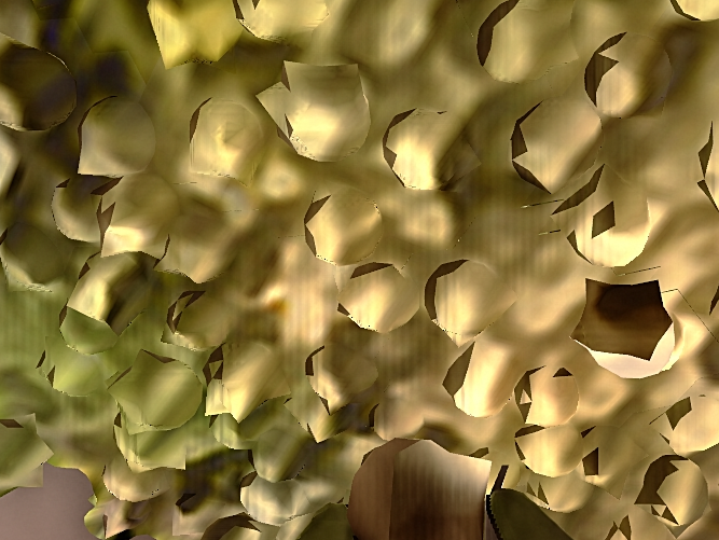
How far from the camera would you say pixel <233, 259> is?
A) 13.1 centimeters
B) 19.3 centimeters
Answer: A
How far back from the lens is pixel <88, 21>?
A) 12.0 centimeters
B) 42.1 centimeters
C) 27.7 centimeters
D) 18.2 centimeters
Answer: A
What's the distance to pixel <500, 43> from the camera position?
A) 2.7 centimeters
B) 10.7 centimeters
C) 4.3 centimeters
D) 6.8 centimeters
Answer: B
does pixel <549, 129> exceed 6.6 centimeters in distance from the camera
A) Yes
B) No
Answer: A
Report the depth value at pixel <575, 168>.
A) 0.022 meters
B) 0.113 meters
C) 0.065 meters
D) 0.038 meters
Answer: B
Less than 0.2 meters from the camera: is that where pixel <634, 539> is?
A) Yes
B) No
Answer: A
